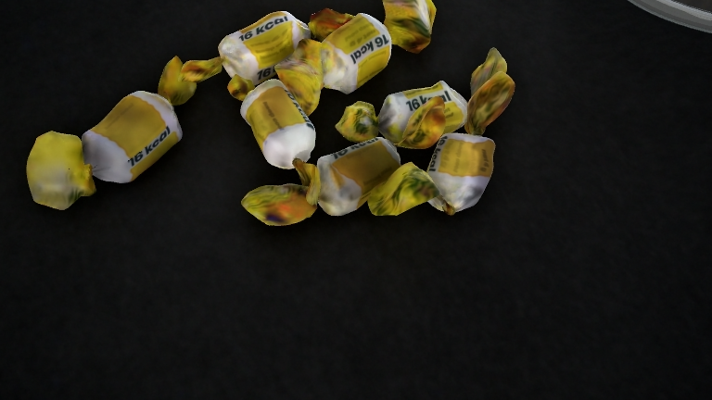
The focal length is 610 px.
**Question:** how far away is the yellow wrapped candy at (x=364, y=43) from the camera in this shot
**Answer:** 175 mm.

**Question:** how far between the yellow wrapped candy at (x=364, y=43) and point (x=448, y=62)
**Answer:** 30 mm.

**Question:** How far from point (x=599, y=301) is point (x=75, y=104)?
**Answer:** 155 mm.

**Question:** What distance is point (x=167, y=18) from the camera at?
**Answer:** 194 mm.

